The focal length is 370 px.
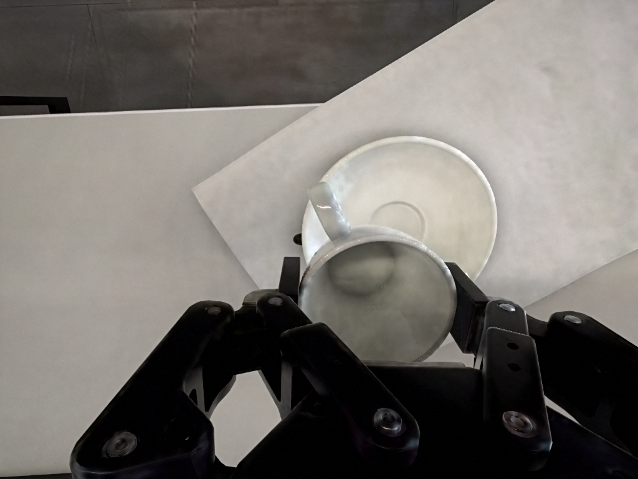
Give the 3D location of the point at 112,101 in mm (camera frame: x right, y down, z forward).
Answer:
(-557, -372, 1007)

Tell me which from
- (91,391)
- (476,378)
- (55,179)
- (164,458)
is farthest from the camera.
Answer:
(91,391)

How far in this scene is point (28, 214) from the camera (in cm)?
23.6

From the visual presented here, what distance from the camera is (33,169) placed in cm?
22.6

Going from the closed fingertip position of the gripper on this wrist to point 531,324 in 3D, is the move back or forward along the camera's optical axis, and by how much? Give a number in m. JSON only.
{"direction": "back", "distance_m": 0.047}

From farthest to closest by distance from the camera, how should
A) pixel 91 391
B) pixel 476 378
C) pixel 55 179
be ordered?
pixel 91 391 > pixel 55 179 > pixel 476 378

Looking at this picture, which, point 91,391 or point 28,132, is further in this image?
point 91,391

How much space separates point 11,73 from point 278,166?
114.6cm

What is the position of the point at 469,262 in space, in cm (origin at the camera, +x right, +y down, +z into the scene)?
(9.6, 1.5, 24.0)

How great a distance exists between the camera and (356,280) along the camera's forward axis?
188 mm

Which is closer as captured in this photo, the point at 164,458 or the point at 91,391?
the point at 164,458

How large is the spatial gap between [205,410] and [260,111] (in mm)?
169

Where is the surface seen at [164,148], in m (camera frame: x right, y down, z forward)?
(-0.093, -0.055, 0.225)

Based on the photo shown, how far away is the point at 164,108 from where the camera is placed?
1.018 meters

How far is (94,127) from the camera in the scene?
21.9cm

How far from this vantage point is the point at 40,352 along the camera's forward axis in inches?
10.66

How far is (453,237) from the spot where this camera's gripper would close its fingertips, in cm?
9.7

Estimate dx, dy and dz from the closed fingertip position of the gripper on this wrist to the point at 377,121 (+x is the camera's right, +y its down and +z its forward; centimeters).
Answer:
(1.4, -8.6, 5.0)

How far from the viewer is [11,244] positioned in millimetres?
242

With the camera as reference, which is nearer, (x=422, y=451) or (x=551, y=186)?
(x=422, y=451)

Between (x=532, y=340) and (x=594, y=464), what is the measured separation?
0.031 m

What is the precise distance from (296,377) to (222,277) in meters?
0.169

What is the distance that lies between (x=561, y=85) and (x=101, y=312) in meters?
0.328

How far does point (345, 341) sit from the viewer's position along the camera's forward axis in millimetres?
167

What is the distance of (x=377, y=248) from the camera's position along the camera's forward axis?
18.2 cm

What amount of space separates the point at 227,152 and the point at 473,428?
19.6cm

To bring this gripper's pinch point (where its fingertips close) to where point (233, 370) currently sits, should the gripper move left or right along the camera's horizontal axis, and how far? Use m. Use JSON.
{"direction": "left", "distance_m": 0.047}
